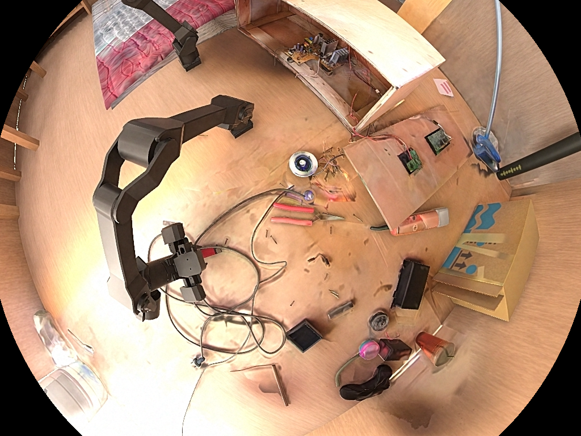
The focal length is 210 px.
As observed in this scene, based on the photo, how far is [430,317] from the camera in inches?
23.39

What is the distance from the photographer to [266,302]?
53.4 centimetres

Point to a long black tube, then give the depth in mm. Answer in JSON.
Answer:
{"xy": [518, 164], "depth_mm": 513}

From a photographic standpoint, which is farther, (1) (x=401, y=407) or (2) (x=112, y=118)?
(2) (x=112, y=118)

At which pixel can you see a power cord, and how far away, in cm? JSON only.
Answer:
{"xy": [231, 313], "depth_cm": 50.6}

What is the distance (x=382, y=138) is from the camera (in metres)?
0.528

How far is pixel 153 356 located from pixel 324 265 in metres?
0.645

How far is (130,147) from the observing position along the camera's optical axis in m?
0.186

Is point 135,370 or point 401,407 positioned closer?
point 401,407

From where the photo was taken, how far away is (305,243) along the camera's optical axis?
21.76 inches

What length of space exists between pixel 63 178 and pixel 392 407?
1.490 metres

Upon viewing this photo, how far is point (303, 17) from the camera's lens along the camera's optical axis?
576 mm

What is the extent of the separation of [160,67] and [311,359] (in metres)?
1.136

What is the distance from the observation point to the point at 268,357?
52.5 centimetres

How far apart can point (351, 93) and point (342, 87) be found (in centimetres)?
3.4

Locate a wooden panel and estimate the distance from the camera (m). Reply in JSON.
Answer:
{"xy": [409, 167], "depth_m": 0.516}

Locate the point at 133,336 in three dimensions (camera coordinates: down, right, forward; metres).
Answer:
(0.397, -0.525, 0.471)

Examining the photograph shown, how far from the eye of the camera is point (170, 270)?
14.36 inches

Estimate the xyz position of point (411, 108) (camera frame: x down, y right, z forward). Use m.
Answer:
(-0.415, 0.458, 0.621)

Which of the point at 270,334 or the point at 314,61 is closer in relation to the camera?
the point at 270,334

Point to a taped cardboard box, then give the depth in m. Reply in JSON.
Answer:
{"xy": [495, 246], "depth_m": 0.432}
